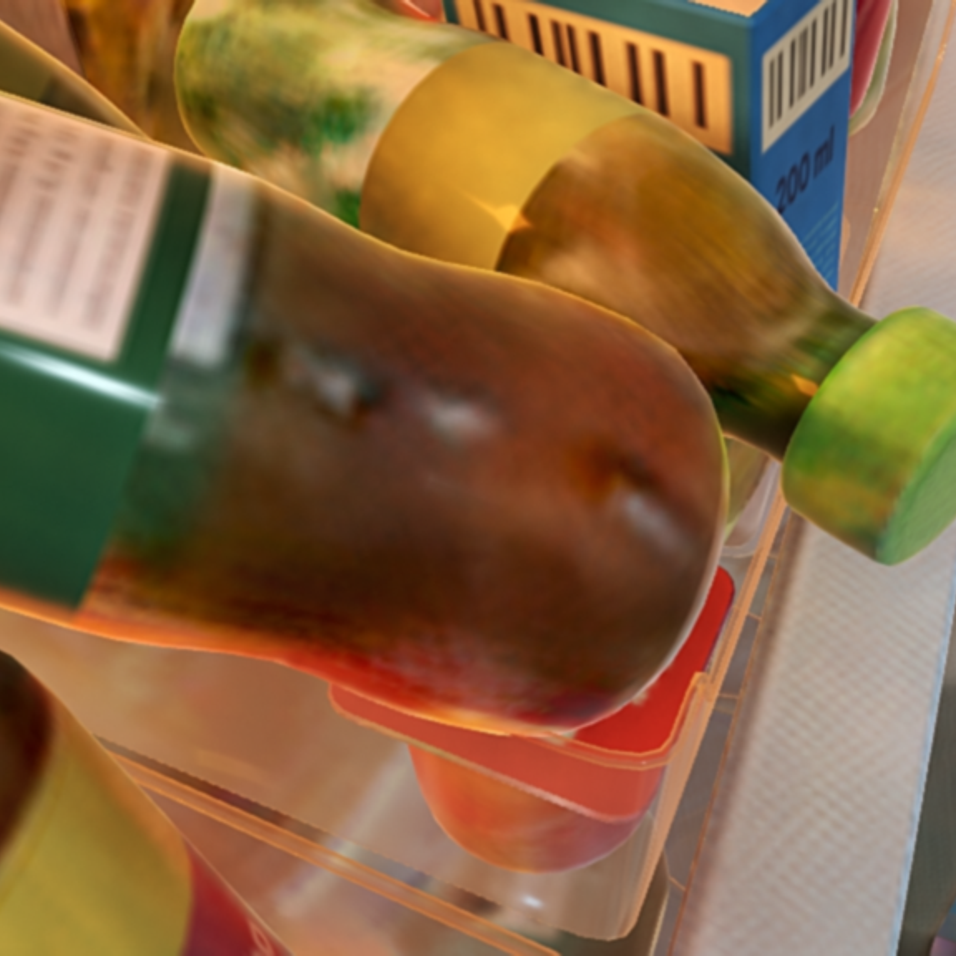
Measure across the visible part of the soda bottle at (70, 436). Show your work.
True span ≈ 4.8 cm
Endpoints: (14, 610), (166, 144)
Span in the image = sqrt((166 - 14)^2 + (610 - 144)^2) = 490 px
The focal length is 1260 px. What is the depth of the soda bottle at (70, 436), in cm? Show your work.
Distance from the camera = focal length * true span / span in the image = 1260 * 4.8 / 490 = 12.3 cm
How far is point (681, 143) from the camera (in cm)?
18.0
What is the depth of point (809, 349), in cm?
16.3
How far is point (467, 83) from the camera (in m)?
0.191
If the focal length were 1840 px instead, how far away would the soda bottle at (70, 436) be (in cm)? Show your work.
Distance from the camera = focal length * true span / span in the image = 1840 * 4.8 / 490 = 18.0 cm
